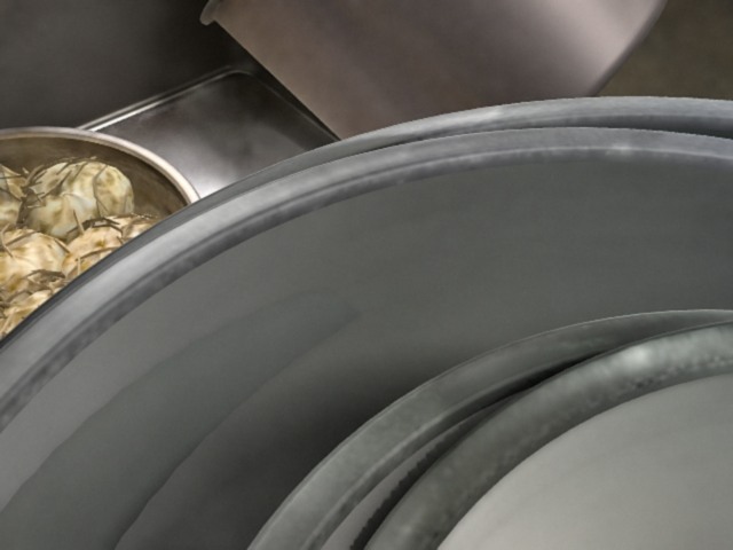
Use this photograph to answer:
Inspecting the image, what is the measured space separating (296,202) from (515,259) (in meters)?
0.053

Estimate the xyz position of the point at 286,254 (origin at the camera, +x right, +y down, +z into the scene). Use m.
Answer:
(-0.013, -0.003, 0.172)

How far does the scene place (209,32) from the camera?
84.9 centimetres

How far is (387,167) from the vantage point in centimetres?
17.4

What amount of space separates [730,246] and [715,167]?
0.066ft

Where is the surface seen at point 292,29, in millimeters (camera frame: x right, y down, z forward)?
(-29, -98, 403)

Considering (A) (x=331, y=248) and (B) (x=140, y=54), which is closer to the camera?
(A) (x=331, y=248)

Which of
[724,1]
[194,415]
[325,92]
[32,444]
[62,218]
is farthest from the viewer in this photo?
[62,218]

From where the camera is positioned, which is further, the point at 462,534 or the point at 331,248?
the point at 331,248

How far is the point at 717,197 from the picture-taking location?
0.192 meters

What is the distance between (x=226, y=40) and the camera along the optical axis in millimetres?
866

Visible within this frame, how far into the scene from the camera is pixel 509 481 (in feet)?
0.513

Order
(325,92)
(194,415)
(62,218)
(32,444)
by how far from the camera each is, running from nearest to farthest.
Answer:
(32,444), (194,415), (325,92), (62,218)

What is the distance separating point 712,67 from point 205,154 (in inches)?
16.41

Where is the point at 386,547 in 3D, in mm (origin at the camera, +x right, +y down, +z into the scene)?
(3, 38, 142)

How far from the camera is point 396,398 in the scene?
199 mm

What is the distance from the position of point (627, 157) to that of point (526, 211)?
0.021m

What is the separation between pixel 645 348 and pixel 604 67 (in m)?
0.258

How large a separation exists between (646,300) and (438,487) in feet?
0.261

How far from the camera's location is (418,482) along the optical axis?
0.148 m

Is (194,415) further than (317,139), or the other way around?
(317,139)

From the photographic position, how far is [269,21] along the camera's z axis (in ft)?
1.334

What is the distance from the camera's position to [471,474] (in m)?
0.148
